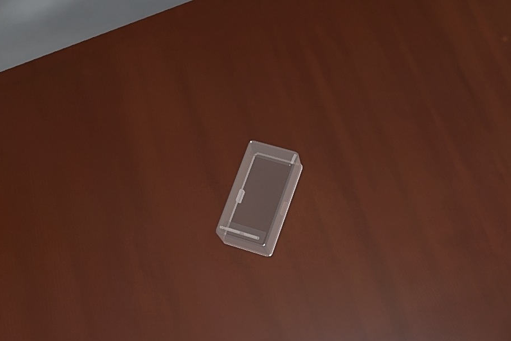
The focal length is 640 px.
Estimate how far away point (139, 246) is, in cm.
39.6
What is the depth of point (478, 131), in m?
0.39
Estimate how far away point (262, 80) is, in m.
0.42
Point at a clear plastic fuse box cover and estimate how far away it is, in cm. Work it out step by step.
Pixel: (264, 216)
Endpoints: (241, 248), (277, 146)
Size in pixels = √((277 - 241)² + (248 - 146)²) = 108 px
Real size ≈ 6.4 cm
Depth = focal length × real size / size in pixels = 640 × 6.4 / 108 = 37.9 cm
